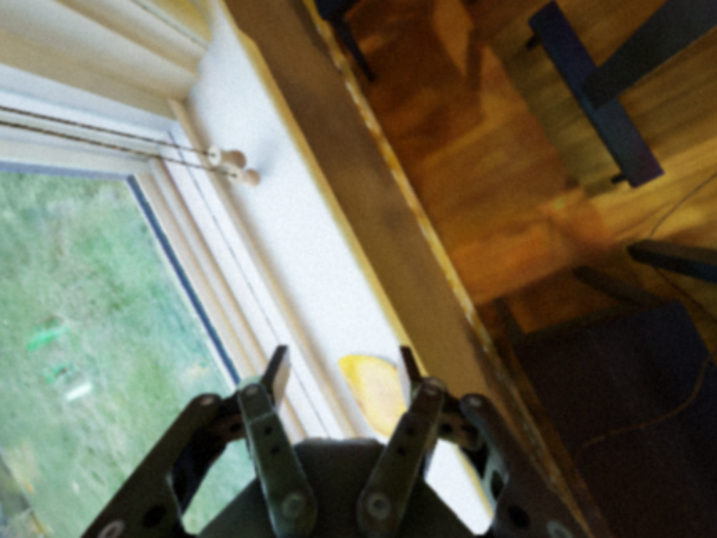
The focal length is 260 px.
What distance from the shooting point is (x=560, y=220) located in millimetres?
1018

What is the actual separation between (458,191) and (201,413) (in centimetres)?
116.4

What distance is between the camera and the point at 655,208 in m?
0.929

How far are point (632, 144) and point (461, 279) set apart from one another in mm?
659

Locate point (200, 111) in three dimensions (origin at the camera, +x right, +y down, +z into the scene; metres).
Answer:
(-0.167, -0.165, 0.266)

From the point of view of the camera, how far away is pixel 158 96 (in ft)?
0.812

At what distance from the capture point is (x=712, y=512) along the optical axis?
2.213ft

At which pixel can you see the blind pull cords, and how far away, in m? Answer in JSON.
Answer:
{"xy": [220, 155], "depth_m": 0.217}

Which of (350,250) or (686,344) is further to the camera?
(686,344)

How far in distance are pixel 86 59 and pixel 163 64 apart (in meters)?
0.053

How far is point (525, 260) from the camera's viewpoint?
3.552 ft

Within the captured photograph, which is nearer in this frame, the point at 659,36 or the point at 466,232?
the point at 659,36

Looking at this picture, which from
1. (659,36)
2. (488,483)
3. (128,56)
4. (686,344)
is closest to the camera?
(488,483)

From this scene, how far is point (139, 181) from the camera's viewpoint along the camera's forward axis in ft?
0.840

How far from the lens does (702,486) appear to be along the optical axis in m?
0.670

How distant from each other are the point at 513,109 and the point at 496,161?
0.600 feet

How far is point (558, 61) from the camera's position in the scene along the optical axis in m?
0.815

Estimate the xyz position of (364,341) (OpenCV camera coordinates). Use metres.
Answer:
(0.004, 0.070, 0.262)
